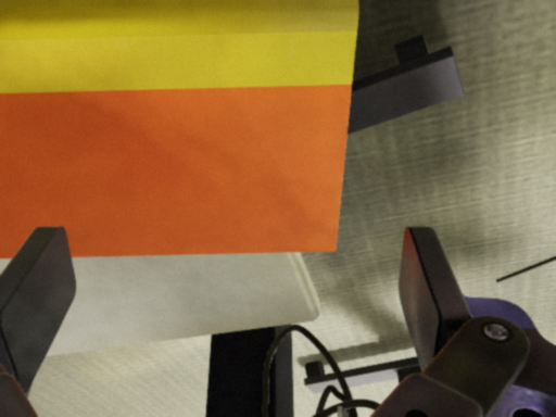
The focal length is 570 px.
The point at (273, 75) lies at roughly 23.6 centimeters from the camera.
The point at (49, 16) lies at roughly 21.5 centimeters from the camera.
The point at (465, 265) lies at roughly 124.0 centimeters from the camera.
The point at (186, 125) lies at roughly 25.7 centimeters from the camera.
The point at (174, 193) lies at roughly 29.4 centimeters from the camera.
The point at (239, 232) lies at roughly 32.1 centimeters from the camera.
